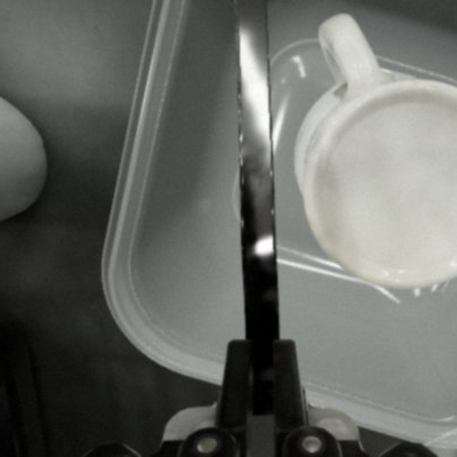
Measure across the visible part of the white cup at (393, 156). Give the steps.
Real span ≈ 6.9 cm
Edges: (329, 256), (442, 82)
Apparent span = √((442 - 329)² + (256 - 82)²) = 207 px
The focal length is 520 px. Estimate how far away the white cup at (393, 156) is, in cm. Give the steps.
Depth = focal length · real span / apparent span = 520 · 6.9 / 207 = 17.3 cm
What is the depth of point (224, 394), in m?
0.13
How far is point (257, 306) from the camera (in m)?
0.15
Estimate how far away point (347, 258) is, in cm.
18.4
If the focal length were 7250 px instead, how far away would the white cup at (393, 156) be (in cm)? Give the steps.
Depth = focal length · real span / apparent span = 7250 · 6.9 / 207 = 241.7 cm
